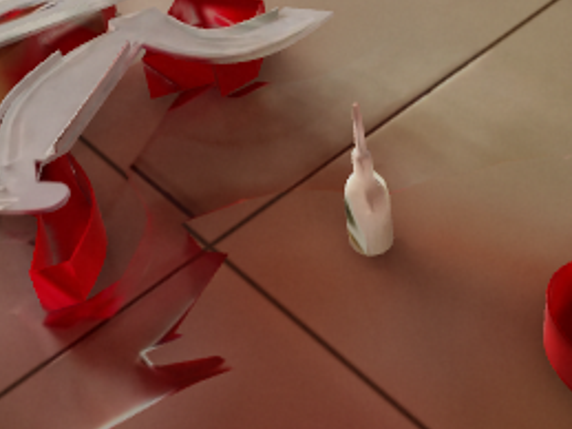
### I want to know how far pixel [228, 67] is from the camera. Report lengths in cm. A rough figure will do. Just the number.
95

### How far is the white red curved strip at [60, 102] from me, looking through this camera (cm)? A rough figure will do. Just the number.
91

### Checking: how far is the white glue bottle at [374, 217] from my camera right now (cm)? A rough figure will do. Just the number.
81

